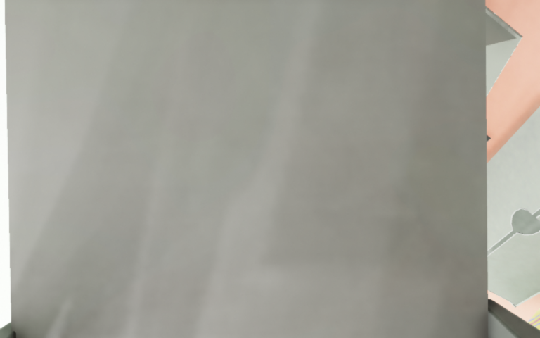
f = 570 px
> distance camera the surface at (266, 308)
About 10.4 centimeters.
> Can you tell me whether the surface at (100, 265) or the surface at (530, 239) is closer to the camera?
The surface at (100, 265).
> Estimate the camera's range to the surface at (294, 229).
About 10.3 centimeters.
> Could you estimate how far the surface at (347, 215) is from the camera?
About 10.4 centimeters.
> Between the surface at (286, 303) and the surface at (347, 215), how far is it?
About 1.9 centimeters.
